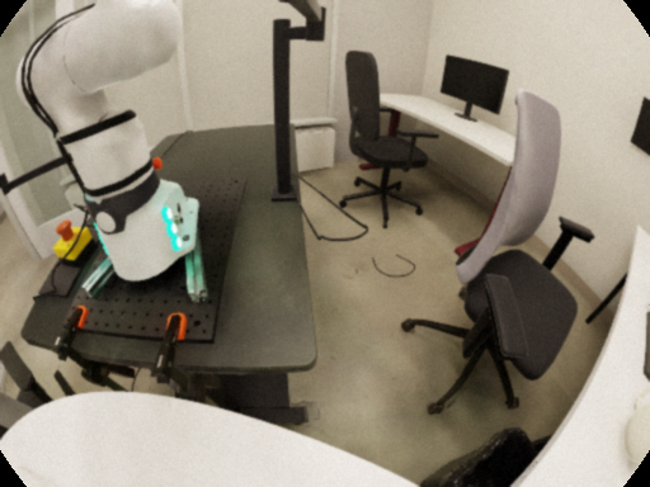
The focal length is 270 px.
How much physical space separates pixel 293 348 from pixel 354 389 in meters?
0.813

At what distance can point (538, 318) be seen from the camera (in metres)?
0.654

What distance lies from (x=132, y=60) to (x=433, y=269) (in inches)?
64.08

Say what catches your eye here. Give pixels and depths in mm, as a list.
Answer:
- desk chair (522,311): 681 mm

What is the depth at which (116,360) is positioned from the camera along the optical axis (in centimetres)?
28.1

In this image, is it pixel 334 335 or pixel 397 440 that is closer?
pixel 397 440

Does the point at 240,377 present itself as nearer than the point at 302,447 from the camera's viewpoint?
No

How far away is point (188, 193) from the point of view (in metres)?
0.588

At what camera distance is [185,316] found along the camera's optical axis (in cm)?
33.6

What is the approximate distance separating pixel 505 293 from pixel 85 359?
84.9 cm

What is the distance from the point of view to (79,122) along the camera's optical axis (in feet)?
0.639

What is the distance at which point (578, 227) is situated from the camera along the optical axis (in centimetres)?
76.9

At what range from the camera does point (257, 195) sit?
23.81 inches

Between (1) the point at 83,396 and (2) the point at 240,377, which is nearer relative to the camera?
(1) the point at 83,396

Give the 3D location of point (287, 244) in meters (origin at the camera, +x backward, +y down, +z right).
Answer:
(-0.482, 0.001, -0.068)

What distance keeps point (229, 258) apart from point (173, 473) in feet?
1.171

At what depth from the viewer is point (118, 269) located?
13.07 inches

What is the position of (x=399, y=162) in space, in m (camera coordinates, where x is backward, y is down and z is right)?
(-1.543, -0.497, 0.458)
